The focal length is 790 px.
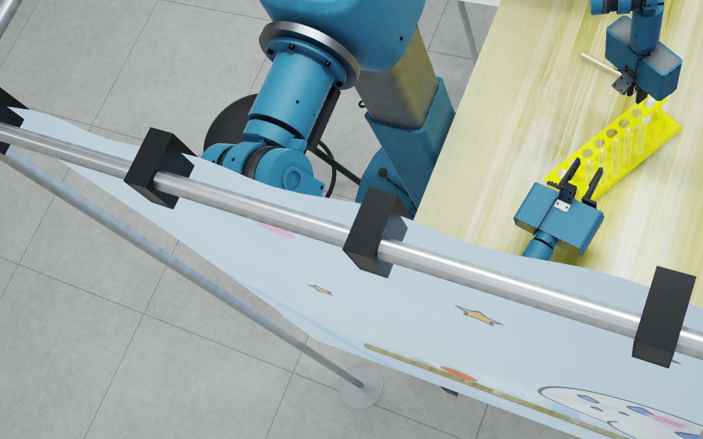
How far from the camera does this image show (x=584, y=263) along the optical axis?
1.583 meters

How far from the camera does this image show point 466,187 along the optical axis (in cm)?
171.8

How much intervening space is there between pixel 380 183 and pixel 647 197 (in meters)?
0.872

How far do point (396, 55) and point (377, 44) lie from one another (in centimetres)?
8.3

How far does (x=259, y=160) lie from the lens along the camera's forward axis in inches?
46.48

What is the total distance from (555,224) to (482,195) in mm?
260

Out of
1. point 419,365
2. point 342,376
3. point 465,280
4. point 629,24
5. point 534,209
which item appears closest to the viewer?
point 465,280

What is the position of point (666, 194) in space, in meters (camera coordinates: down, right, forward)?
(-0.050, 0.635, 1.586)

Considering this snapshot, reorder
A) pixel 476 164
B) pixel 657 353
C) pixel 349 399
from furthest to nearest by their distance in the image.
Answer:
pixel 349 399 > pixel 476 164 > pixel 657 353

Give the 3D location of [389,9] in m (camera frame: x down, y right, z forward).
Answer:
(-0.346, 0.063, 1.296)

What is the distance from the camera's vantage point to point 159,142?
2.502ft

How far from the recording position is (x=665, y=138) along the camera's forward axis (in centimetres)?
161.4

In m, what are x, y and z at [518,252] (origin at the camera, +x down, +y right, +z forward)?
(0.069, 0.346, 1.630)

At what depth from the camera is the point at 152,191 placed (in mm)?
758

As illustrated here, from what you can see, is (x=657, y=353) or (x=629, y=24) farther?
(x=629, y=24)

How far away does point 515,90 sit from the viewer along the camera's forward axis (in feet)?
5.814

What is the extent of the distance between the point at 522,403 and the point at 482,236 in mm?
354

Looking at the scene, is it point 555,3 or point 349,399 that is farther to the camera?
point 349,399

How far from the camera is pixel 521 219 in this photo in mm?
1490

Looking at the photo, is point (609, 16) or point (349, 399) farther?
point (349, 399)

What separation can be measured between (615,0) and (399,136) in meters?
0.604

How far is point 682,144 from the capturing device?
1.615 meters

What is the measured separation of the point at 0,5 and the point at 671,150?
127.9 centimetres
